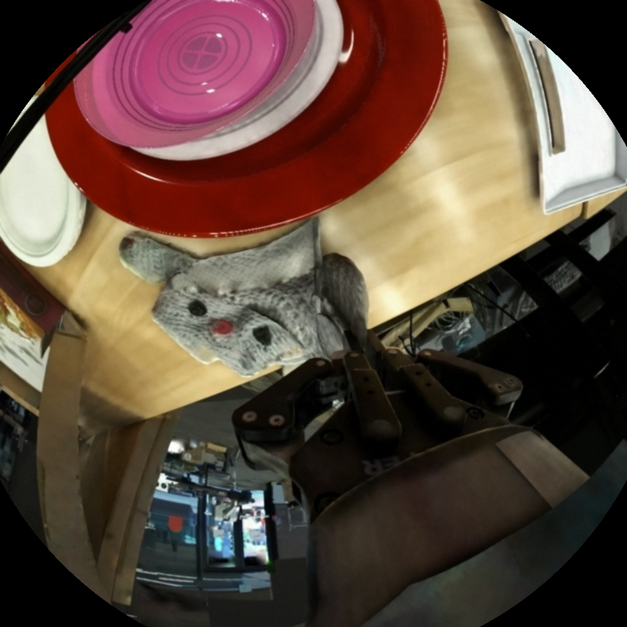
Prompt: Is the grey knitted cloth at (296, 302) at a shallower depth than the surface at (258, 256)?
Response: no

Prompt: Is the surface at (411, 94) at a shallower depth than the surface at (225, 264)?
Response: yes

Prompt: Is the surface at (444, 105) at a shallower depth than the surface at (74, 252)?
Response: yes

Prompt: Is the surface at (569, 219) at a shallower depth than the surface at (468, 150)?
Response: no

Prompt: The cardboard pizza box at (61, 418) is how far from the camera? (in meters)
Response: 0.125

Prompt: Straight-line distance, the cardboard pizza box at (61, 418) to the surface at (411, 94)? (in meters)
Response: 0.370

